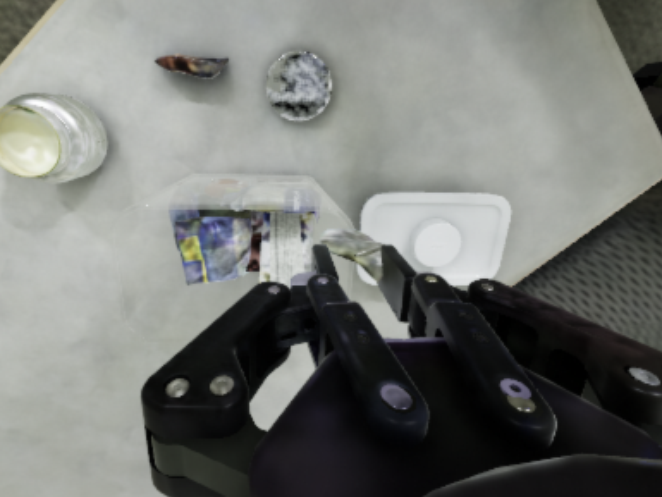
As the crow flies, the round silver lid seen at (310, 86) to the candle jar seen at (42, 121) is 23.7 cm.
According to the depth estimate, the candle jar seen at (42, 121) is 23.8 cm from the camera.
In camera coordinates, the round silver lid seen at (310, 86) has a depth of 29.7 cm.
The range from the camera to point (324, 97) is 30.4 cm.
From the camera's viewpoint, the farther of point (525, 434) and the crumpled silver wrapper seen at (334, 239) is the crumpled silver wrapper seen at (334, 239).
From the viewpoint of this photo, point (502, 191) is 39.4 cm away.
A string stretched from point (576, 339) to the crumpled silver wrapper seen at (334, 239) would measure 10.1 cm.
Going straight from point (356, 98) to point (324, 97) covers 3.8 cm.
